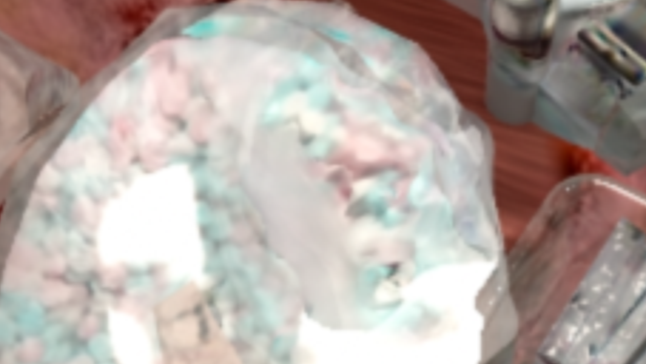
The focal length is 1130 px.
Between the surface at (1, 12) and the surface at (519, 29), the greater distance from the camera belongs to the surface at (1, 12).
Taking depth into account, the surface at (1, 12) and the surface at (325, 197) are 520 mm apart.
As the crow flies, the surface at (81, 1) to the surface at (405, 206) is 525 mm.
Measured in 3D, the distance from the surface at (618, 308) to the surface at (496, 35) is 292 mm.
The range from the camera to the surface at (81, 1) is 1343 mm.
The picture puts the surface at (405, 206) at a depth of 1035 mm.
